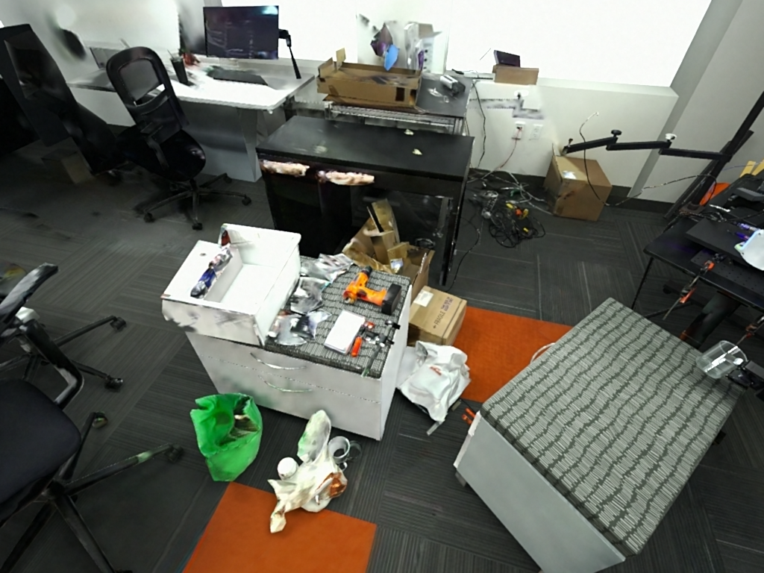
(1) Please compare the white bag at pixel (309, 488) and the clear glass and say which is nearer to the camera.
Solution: The clear glass.
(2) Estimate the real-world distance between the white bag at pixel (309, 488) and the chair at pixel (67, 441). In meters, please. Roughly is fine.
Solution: 0.8 metres.
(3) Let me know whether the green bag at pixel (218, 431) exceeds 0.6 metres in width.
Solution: No.
